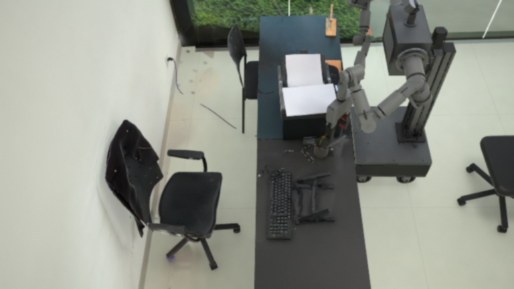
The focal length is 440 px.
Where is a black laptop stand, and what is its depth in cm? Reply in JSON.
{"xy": [314, 216], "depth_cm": 236.5}
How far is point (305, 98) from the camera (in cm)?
254.2
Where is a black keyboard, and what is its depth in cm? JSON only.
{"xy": [275, 198], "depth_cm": 250.4}
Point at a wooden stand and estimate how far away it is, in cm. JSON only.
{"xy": [329, 25], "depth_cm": 332.7}
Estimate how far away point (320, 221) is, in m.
2.42
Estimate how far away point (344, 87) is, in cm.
215.4
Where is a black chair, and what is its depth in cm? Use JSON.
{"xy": [253, 87], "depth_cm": 341.0}
